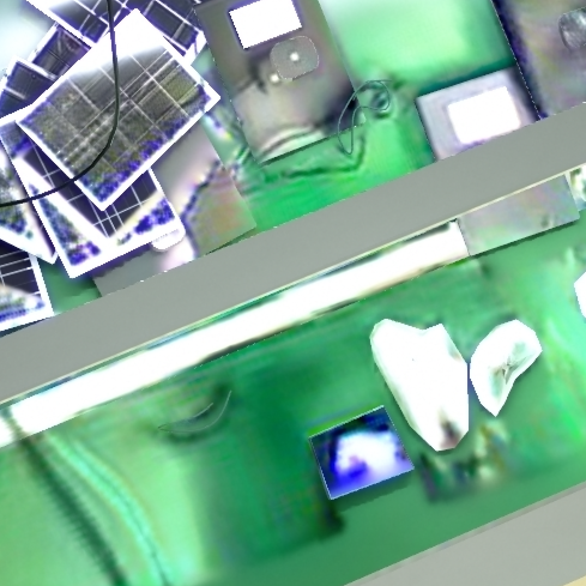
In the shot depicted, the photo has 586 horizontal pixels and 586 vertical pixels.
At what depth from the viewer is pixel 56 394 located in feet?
8.085

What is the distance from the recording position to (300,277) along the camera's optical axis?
1.263m

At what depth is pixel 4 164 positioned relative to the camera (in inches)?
96.49

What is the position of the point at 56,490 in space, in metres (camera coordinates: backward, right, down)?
(-2.454, -0.316, 0.264)

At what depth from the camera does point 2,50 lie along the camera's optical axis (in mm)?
2497

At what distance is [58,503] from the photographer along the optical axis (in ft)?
8.048

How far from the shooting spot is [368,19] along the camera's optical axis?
2565 millimetres

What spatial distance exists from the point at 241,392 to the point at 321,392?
0.110 m

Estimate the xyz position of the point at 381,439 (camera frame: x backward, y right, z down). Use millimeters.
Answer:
(-2486, 120, 198)

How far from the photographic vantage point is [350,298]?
99.28 inches

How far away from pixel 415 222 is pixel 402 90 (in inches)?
51.55

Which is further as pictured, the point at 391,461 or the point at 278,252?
the point at 391,461

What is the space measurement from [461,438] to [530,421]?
101mm

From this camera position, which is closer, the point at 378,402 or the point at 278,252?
the point at 278,252

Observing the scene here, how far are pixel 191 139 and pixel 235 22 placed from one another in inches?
6.77

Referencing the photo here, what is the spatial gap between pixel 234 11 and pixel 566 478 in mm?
788

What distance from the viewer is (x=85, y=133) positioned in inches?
96.86

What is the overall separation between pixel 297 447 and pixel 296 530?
0.112m

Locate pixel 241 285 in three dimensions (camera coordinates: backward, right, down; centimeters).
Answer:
(-125.7, -3.5, -0.5)

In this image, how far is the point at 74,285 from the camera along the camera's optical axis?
97.90 inches

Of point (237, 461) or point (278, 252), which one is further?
point (237, 461)
